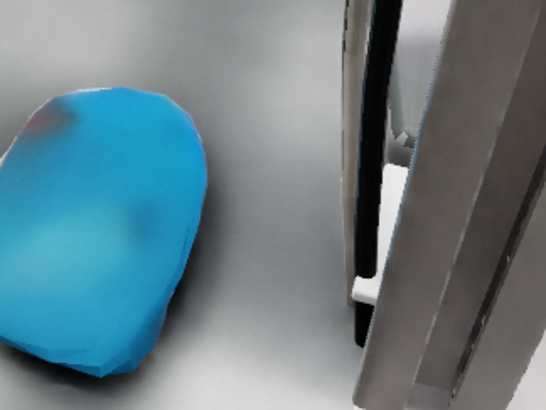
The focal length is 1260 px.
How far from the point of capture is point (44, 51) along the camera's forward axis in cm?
30.9

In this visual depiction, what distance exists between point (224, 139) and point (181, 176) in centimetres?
2.5

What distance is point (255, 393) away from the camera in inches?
10.30

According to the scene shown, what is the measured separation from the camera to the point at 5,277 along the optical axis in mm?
258

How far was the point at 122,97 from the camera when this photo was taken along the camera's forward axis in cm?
28.7

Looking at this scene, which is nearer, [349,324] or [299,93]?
[349,324]

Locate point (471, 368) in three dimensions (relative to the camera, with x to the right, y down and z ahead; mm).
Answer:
(37, 30, 236)

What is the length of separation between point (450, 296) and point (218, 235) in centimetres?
6.7

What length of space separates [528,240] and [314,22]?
135mm

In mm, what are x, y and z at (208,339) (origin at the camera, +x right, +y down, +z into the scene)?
(-14, 29, 268)

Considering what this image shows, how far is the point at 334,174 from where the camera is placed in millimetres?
293

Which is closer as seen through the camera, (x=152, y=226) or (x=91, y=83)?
(x=152, y=226)

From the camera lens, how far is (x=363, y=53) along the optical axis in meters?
0.226

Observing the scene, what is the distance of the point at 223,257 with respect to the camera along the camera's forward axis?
279mm

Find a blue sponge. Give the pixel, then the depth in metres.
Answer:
(93,255), 0.260 metres

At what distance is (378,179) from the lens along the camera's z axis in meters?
0.234

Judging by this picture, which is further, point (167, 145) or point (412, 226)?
point (167, 145)

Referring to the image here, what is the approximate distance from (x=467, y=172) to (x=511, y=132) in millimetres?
10
